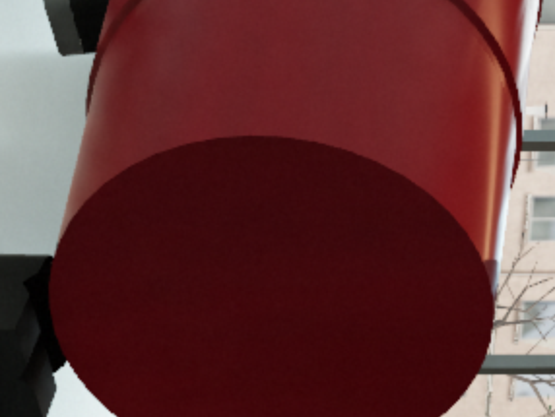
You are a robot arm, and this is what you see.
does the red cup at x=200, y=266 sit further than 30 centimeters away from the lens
no
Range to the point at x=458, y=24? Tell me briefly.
It's about 14.2 centimeters away.
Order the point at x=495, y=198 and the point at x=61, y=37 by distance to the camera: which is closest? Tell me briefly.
the point at x=495, y=198
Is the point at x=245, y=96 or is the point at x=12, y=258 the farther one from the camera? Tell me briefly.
It's the point at x=12, y=258.
